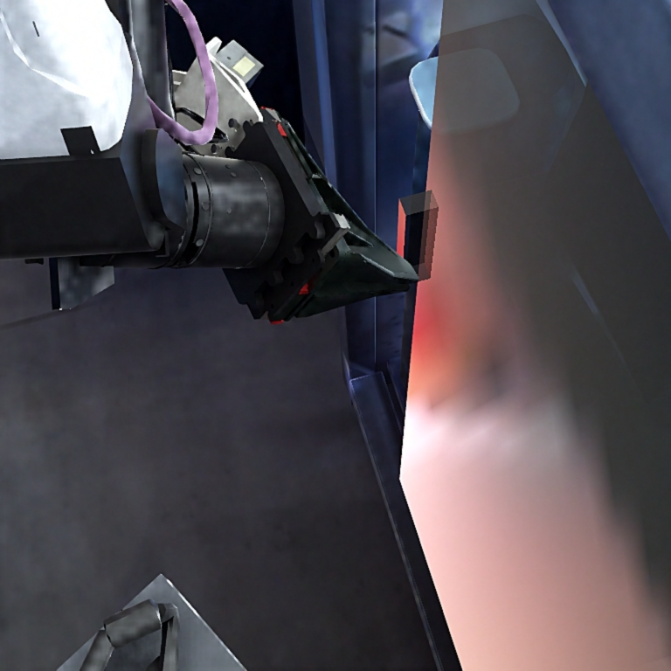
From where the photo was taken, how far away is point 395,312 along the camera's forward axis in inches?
39.46

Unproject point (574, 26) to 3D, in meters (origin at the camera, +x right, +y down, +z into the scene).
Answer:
(0.062, -0.080, 0.222)

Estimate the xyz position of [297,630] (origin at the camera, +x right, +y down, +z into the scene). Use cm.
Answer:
(-4.7, 36.3, 106.1)

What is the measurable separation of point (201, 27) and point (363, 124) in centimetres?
45.1

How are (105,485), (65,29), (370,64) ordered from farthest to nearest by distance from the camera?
(105,485) > (370,64) > (65,29)

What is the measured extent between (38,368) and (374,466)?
51.3cm

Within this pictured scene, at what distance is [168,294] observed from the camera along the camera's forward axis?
1.274m

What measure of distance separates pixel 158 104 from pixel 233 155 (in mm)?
81

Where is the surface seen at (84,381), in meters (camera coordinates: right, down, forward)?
(-0.355, 0.065, 1.218)

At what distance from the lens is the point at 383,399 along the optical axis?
1076 millimetres

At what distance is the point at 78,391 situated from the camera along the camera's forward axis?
1.212 metres

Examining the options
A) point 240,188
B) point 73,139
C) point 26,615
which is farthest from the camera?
point 26,615

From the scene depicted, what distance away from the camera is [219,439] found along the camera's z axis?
117.2 centimetres

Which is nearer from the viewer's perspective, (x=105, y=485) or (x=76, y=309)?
(x=105, y=485)

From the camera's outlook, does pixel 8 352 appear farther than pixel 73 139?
Yes

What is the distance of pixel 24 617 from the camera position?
3.546 feet

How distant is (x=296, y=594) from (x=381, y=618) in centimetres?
10.9

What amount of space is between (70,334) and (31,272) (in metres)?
0.129

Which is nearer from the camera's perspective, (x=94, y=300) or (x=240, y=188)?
(x=240, y=188)

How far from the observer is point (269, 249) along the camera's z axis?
446mm

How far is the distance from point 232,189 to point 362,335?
584 mm

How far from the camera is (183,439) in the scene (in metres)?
1.174

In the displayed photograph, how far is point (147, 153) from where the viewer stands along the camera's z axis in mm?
315
